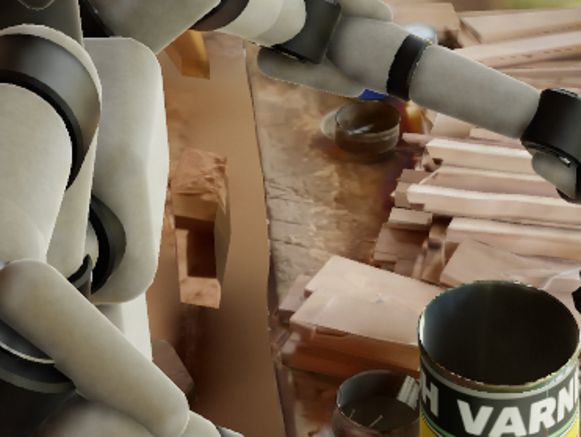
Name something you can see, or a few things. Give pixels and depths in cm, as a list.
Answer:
- large yellow can [469,389]: 127.6 cm
- small nail tin [382,398]: 153.7 cm
- wooden board [378,342]: 152.5 cm
- open metal tin [375,137]: 192.8 cm

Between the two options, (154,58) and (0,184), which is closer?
(0,184)

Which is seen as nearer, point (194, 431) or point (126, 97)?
point (194, 431)

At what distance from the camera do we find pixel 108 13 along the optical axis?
1.13 metres

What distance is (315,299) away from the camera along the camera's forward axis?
159.8 cm

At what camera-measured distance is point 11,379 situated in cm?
62.1

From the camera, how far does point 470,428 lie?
1301 mm

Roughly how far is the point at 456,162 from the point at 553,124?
49.8 cm

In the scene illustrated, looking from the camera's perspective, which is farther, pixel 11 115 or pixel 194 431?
pixel 11 115

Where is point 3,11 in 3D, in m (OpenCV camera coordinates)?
(-0.191, -0.137, 0.968)

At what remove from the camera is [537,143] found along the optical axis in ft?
4.35

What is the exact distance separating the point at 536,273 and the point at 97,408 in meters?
1.04

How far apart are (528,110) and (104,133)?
0.51 m

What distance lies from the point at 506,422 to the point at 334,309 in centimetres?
33.8

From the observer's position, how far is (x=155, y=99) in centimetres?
106.1

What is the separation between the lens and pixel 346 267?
65.64 inches

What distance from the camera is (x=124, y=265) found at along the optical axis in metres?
0.99

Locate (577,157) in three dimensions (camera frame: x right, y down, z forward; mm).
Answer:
(270, -58, 1325)
